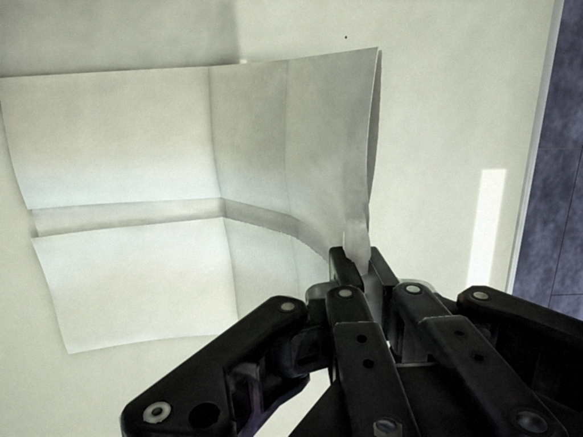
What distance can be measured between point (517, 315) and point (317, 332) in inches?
2.15

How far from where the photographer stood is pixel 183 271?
269 millimetres

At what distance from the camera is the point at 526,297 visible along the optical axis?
1294 mm

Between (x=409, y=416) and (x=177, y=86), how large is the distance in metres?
0.209

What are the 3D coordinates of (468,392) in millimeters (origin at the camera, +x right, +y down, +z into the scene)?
(35, 35, 83)

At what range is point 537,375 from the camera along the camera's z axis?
11.1 cm

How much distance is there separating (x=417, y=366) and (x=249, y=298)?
0.576 ft

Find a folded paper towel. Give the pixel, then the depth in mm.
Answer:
(190, 231), 257 mm

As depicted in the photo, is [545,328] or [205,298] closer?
[545,328]

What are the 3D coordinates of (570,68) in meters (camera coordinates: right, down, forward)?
(0.725, -0.390, 1.078)

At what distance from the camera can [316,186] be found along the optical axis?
0.596ft

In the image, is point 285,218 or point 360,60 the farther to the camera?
point 285,218

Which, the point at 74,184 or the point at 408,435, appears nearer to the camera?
the point at 408,435

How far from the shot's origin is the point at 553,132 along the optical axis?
1130 millimetres

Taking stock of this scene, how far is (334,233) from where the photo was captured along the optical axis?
175 mm

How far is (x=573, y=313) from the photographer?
1.322m

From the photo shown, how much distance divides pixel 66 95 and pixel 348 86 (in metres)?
0.164

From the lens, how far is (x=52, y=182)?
24.2cm
